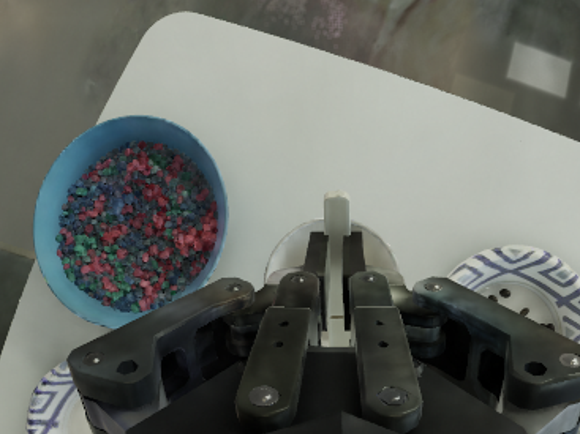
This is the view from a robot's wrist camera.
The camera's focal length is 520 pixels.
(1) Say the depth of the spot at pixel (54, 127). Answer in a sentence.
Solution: From where the picture was taken, the spot at pixel (54, 127) is about 137 cm away.
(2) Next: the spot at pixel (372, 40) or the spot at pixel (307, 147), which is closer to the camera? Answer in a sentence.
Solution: Comparing the spot at pixel (372, 40) with the spot at pixel (307, 147), the nearer to the camera is the spot at pixel (307, 147).
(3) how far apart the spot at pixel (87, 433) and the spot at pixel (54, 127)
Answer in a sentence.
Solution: The spot at pixel (87, 433) and the spot at pixel (54, 127) sit about 113 cm from each other.
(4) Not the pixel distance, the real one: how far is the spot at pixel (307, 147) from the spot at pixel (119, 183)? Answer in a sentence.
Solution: Measured point to point, the spot at pixel (307, 147) and the spot at pixel (119, 183) are 17 cm apart.
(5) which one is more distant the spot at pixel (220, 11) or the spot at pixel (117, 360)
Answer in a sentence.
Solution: Measured from the camera, the farther of the spot at pixel (220, 11) and the spot at pixel (117, 360) is the spot at pixel (220, 11).
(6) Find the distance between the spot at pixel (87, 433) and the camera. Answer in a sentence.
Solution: The z-distance from the camera to the spot at pixel (87, 433) is 44 cm.
